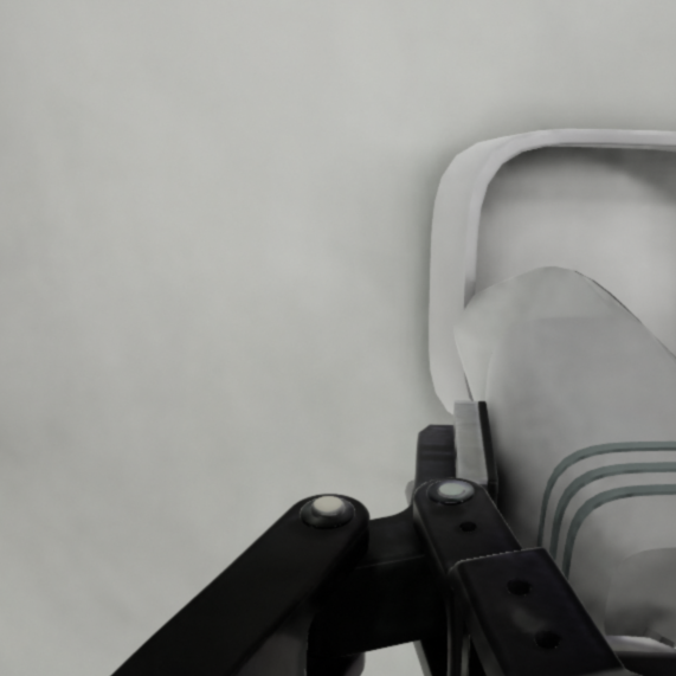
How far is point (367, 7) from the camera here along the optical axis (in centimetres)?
21.3

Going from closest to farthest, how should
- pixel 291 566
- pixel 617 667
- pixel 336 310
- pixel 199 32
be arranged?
pixel 617 667, pixel 291 566, pixel 199 32, pixel 336 310

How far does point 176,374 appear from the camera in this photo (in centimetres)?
25.2

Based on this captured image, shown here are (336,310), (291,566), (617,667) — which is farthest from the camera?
(336,310)

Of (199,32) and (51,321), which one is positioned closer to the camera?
(199,32)

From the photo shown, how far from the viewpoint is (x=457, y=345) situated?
0.654 ft

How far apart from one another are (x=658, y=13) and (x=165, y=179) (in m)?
0.147

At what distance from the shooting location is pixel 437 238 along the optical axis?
21.2 centimetres

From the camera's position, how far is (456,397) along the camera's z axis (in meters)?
0.214

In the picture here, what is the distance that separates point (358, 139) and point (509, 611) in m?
0.163

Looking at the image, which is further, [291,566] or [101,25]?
[101,25]

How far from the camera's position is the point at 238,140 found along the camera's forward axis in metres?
0.228

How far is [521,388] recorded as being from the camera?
0.133 metres

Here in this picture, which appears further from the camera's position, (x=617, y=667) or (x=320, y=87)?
(x=320, y=87)

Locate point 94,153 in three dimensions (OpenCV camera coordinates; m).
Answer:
(-0.069, -0.053, 0.234)

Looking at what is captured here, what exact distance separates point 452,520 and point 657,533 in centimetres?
2.9

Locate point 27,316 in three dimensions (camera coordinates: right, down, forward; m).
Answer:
(-0.091, -0.007, 0.252)

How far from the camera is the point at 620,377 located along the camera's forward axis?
13.0 cm

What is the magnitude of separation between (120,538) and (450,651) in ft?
0.621

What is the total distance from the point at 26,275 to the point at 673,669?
213mm

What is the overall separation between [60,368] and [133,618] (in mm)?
89

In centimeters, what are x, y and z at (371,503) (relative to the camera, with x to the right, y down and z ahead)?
(1.1, 5.3, 25.9)

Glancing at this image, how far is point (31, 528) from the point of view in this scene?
10.79 inches
